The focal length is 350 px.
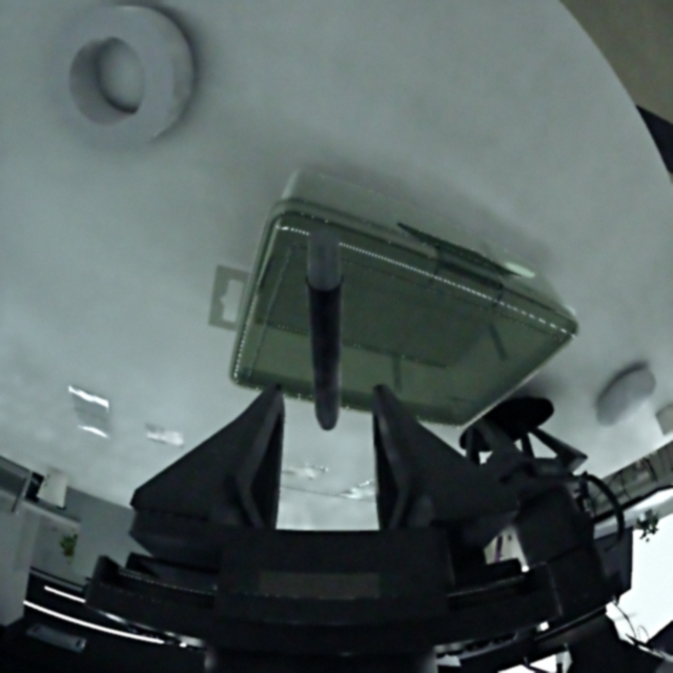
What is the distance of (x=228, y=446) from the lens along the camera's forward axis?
9.0cm

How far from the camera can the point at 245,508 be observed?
3.28 inches

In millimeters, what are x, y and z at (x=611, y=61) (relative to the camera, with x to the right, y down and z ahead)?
(747, -747, 522)

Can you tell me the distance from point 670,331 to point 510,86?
29.8cm

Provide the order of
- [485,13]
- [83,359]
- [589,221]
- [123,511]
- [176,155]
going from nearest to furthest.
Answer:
[485,13] → [176,155] → [589,221] → [83,359] → [123,511]

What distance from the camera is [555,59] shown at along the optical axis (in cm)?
9.9

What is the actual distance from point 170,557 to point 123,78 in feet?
0.606

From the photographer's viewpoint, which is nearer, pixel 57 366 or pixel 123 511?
pixel 57 366

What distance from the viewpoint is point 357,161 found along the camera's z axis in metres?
0.147

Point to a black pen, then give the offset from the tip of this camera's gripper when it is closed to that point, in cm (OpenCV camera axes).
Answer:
(327, 310), offset (0.0, -3.3, -2.1)

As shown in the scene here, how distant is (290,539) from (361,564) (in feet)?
0.048

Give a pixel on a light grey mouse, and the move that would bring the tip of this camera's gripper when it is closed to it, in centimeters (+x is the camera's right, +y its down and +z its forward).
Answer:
[629,400], offset (30.5, 4.2, 12.5)

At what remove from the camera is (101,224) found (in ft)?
0.543

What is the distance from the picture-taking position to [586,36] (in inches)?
3.37

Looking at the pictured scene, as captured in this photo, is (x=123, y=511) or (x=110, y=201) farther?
(x=123, y=511)

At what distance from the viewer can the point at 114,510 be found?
2.941 ft

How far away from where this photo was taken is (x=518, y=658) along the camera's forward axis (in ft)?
0.488

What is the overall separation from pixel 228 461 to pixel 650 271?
29.2 cm

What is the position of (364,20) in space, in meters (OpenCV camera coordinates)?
(0.011, -0.124, 0.098)
